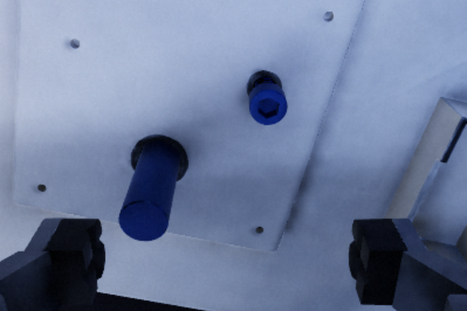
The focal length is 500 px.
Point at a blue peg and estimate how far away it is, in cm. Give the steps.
Position in the image: (152, 215)
Endpoints: (130, 184), (173, 198)
Size in pixels = √((173 - 130)² + (198 - 184)²) = 45 px
Physical size ≈ 1.5 cm
Distance = focal length · physical size / size in pixels = 500 · 1.5 / 45 = 16.7 cm
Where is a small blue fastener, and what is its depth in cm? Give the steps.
Position in the image: (272, 106)
Endpoints: (249, 109), (284, 92)
Size in pixels = √((284 - 249)² + (109 - 92)²) = 39 px
Physical size ≈ 1.3 cm
Distance = focal length · physical size / size in pixels = 500 · 1.3 / 39 = 16.7 cm
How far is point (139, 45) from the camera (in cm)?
17.1
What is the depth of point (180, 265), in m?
0.228
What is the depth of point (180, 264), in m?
0.228
